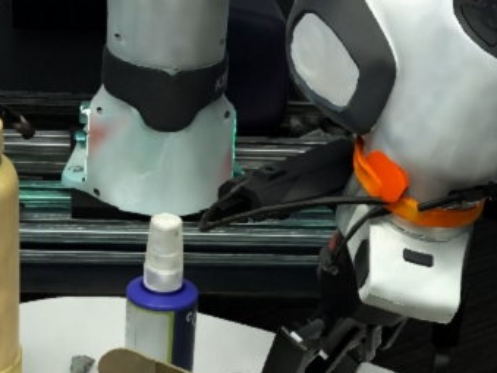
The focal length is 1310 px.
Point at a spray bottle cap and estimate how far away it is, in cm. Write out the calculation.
Position in the image: (170, 250)
Edge pixels: (164, 213), (164, 272)
Span in the image = 272 − 213 = 59 px
Actual span ≈ 4.1 cm
Distance = focal length × actual span ÷ span in the image = 1310 × 4.1 ÷ 59 = 91.0 cm
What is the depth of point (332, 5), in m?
0.835
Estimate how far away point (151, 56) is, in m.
1.185
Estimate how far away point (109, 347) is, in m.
1.130
